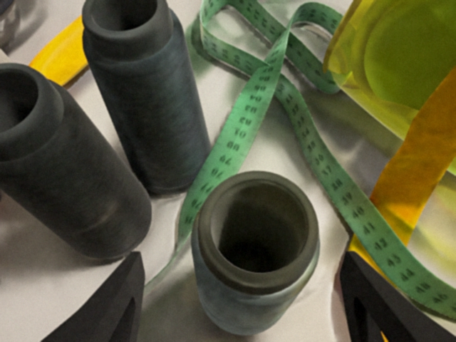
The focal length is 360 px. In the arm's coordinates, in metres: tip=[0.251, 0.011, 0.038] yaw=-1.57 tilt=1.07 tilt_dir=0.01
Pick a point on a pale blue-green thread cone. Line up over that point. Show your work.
Pale blue-green thread cone: at (231, 253)
Spot straight below the gripper: (240, 275)
Error right in the image ≈ -0.003 m
Error up in the image ≈ 0.010 m
Image right, in the arm's axes = (cos(yaw), sin(yaw)) = (cos(-1.57), sin(-1.57)) = (0.001, -1.000)
Image up, in the arm's axes = (-sin(yaw), cos(yaw)) = (1.000, 0.001)
Move = error right * image right + error up * image up = -0.003 * (0.001, -1.000) + 0.010 * (1.000, 0.001) = (0.010, 0.003) m
New position = tip + move = (0.251, 0.011) + (0.010, 0.003) = (0.261, 0.014) m
Distance to move = sqrt(0.010^2 + 0.003^2) = 0.010 m
Already lined up (within 0.02 m)? 0.010 < 0.02, so yes
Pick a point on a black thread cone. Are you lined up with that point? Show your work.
Black thread cone: at (61, 150)
Spot straight below the gripper: (240, 275)
Error right in the image ≈ -0.059 m
Error up in the image ≈ 0.031 m
Image right, in the arm's axes = (cos(yaw), sin(yaw)) = (cos(-1.57), sin(-1.57)) = (0.001, -1.000)
Image up, in the arm's axes = (-sin(yaw), cos(yaw)) = (1.000, 0.001)
Move = error right * image right + error up * image up = -0.059 * (0.001, -1.000) + 0.031 * (1.000, 0.001) = (0.031, 0.059) m
New position = tip + move = (0.251, 0.011) + (0.031, 0.059) = (0.282, 0.070) m
Distance to move = sqrt(0.031^2 + 0.059^2) = 0.067 m
Lined up (within 0.02 m)? 0.067 >= 0.02, so no
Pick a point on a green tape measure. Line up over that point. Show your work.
Green tape measure: at (318, 152)
Spot straight below the gripper: (240, 275)
Error right in the image ≈ 0.050 m
Error up in the image ≈ 0.080 m
Image right, in the arm's axes = (cos(yaw), sin(yaw)) = (cos(-1.57), sin(-1.57)) = (0.001, -1.000)
Image up, in the arm's axes = (-sin(yaw), cos(yaw)) = (1.000, 0.001)
Move = error right * image right + error up * image up = 0.050 * (0.001, -1.000) + 0.080 * (1.000, 0.001) = (0.080, -0.050) m
New position = tip + move = (0.251, 0.011) + (0.080, -0.050) = (0.331, -0.039) m
Distance to move = sqrt(0.080^2 + (-0.050)^2) = 0.094 m
Already lined up (within 0.02 m)? 0.094 >= 0.02, so no
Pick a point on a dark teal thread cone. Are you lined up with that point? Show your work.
Dark teal thread cone: at (154, 66)
Spot straight below the gripper: (240, 275)
Error right in the image ≈ -0.031 m
Error up in the image ≈ 0.066 m
Image right, in the arm's axes = (cos(yaw), sin(yaw)) = (cos(-1.57), sin(-1.57)) = (0.001, -1.000)
Image up, in the arm's axes = (-sin(yaw), cos(yaw)) = (1.000, 0.001)
Move = error right * image right + error up * image up = -0.031 * (0.001, -1.000) + 0.066 * (1.000, 0.001) = (0.066, 0.031) m
New position = tip + move = (0.251, 0.011) + (0.066, 0.031) = (0.317, 0.042) m
Distance to move = sqrt(0.066^2 + 0.031^2) = 0.073 m
Lined up (within 0.02 m)? 0.073 >= 0.02, so no
